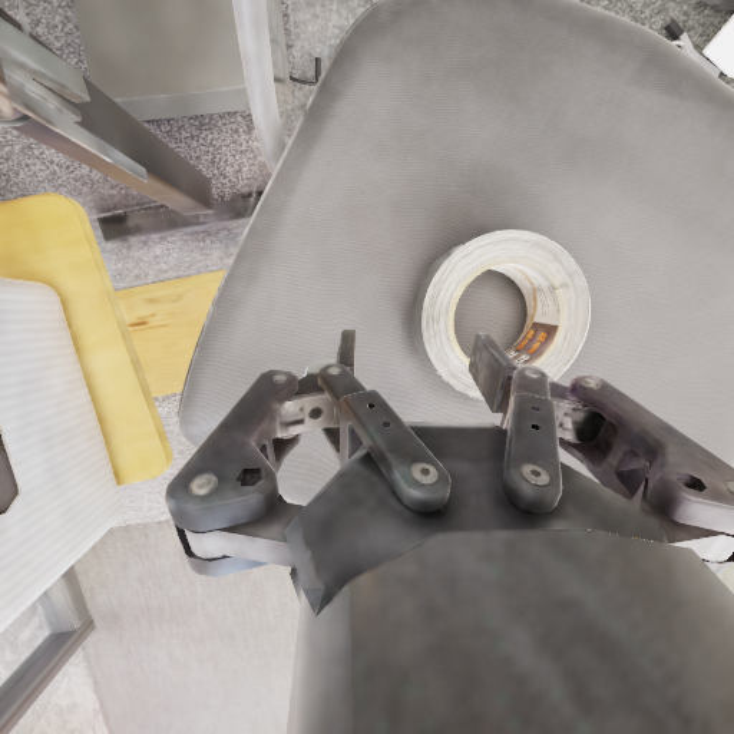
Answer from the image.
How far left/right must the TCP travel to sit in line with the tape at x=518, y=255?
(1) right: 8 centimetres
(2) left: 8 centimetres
1
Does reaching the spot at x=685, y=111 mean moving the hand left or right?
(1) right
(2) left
1
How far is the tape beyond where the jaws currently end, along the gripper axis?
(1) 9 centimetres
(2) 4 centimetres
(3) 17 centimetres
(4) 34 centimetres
1
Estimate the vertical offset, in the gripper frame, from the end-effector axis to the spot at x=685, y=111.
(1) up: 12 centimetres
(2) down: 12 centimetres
1
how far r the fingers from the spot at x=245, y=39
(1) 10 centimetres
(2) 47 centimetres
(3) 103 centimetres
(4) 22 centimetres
4
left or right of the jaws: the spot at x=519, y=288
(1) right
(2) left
1
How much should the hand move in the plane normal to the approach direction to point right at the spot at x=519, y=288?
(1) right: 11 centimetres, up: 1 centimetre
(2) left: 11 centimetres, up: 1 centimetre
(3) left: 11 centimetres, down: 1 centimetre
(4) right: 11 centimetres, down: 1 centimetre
4
